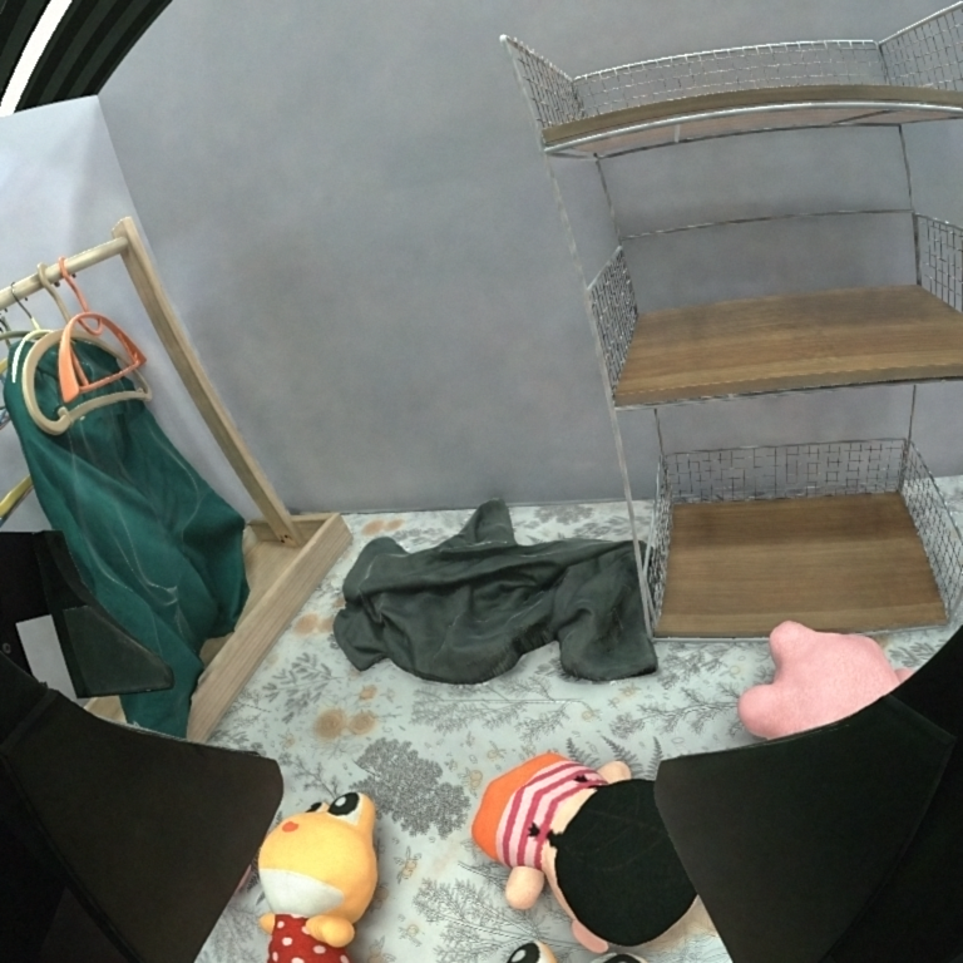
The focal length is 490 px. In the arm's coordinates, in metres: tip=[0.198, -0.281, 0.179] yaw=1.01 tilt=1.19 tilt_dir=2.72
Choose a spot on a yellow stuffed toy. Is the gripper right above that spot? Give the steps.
Yellow stuffed toy: at (314, 877)
Where the gripper would land: (593, 894)
Offset right in the image: about -0.183 m
Offset up in the image: about 0.016 m
Image right, in the arm's axes = (cos(yaw), sin(yaw)) = (cos(1.01), sin(1.01)) = (0.532, 0.847)
Image up, in the arm's axes = (-sin(yaw), cos(yaw)) = (-0.847, 0.532)
Move = offset right * image right + offset up * image up = -0.183 * (0.532, 0.847) + 0.016 * (-0.847, 0.532) = (-0.111, -0.146) m
Goal = tip + move = (0.198, -0.281) + (-0.111, -0.146) = (0.087, -0.427) m
Distance to move = sqrt((-0.111)^2 + (-0.146)^2) = 0.183 m
Lined up (within 0.02 m)? 0.183 >= 0.02, so no
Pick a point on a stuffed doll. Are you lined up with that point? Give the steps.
Stuffed doll: at (538, 833)
Where the gripper would land: (593, 894)
Offset right in the image: about -0.032 m
Offset up in the image: about 0.049 m
Image right, in the arm's axes = (cos(yaw), sin(yaw)) = (cos(1.01), sin(1.01)) = (0.532, 0.847)
Image up, in the arm's axes = (-sin(yaw), cos(yaw)) = (-0.847, 0.532)
Move = offset right * image right + offset up * image up = -0.032 * (0.532, 0.847) + 0.049 * (-0.847, 0.532) = (-0.059, -0.001) m
Goal = tip + move = (0.198, -0.281) + (-0.059, -0.001) = (0.139, -0.282) m
Distance to move = sqrt((-0.059)^2 + (-0.001)^2) = 0.059 m
Lined up (within 0.02 m)? 0.059 >= 0.02, so no
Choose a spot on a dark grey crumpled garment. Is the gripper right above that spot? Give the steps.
Dark grey crumpled garment: at (592, 597)
Where the gripper would land: (593, 894)
Offset right in the image: about 0.031 m
Offset up in the image: about 0.280 m
Image right, in the arm's axes = (cos(yaw), sin(yaw)) = (cos(1.01), sin(1.01)) = (0.532, 0.847)
Image up, in the arm's axes = (-sin(yaw), cos(yaw)) = (-0.847, 0.532)
Move = offset right * image right + offset up * image up = 0.031 * (0.532, 0.847) + 0.280 * (-0.847, 0.532) = (-0.221, 0.175) m
Goal = tip + move = (0.198, -0.281) + (-0.221, 0.175) = (-0.023, -0.106) m
Distance to move = sqrt((-0.221)^2 + 0.175^2) = 0.282 m
Lined up (within 0.02 m)? 0.282 >= 0.02, so no
